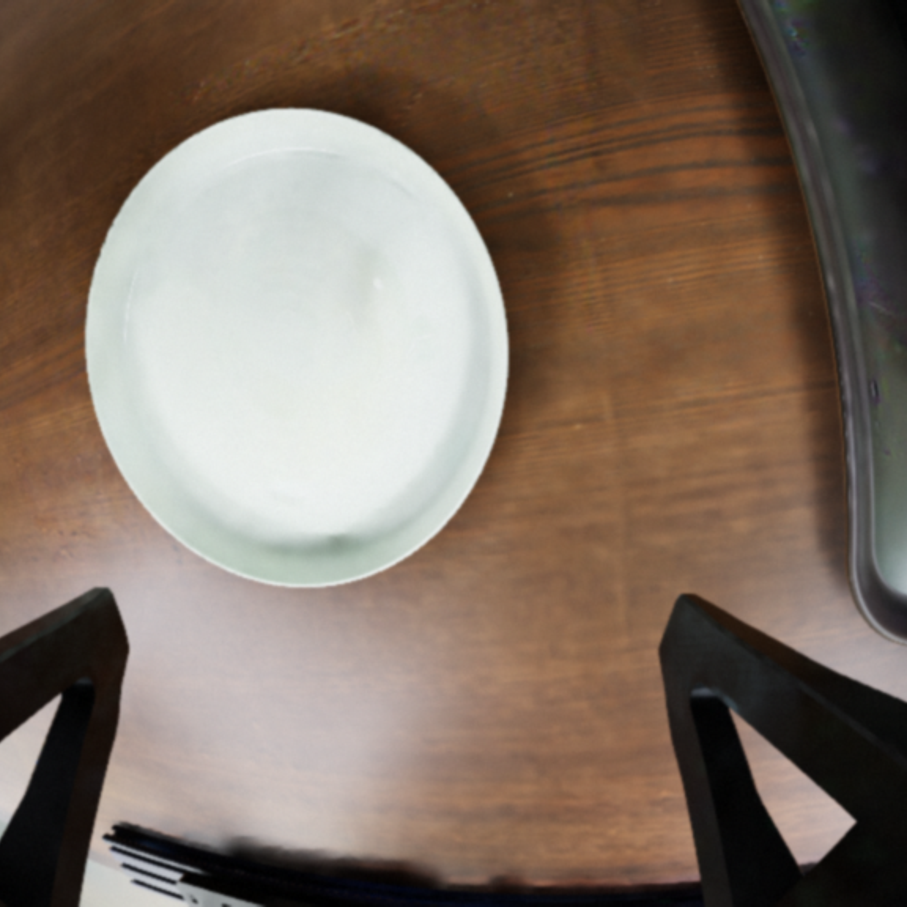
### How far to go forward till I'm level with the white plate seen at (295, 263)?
16.3 centimetres along the approach axis.

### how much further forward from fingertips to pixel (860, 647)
Looks like 6.1 centimetres.

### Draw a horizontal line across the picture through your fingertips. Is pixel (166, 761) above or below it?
In the picture, pixel (166, 761) is below the fingertips.

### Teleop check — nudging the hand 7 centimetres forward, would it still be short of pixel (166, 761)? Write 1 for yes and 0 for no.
1

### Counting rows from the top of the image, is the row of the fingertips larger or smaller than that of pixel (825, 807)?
The row number is smaller for the fingertips.

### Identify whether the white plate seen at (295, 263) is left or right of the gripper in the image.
I'd say left.

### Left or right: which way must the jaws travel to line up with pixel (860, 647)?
Going by the photo, right.

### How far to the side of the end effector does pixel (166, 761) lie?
14.8 centimetres to the left or so.

